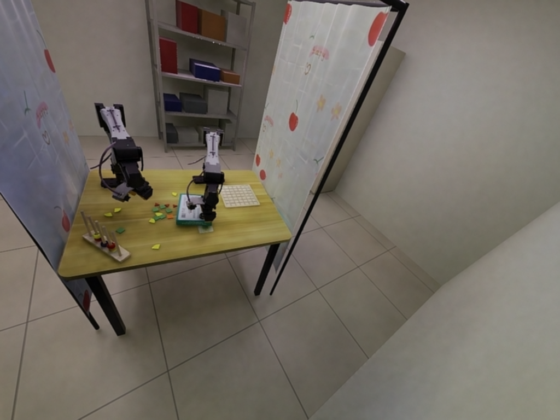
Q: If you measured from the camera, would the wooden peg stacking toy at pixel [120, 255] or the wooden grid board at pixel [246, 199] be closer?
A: the wooden peg stacking toy
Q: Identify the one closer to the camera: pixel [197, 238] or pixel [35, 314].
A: pixel [197, 238]
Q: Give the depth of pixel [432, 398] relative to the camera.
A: roughly 45.5 cm
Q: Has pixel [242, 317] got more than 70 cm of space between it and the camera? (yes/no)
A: yes
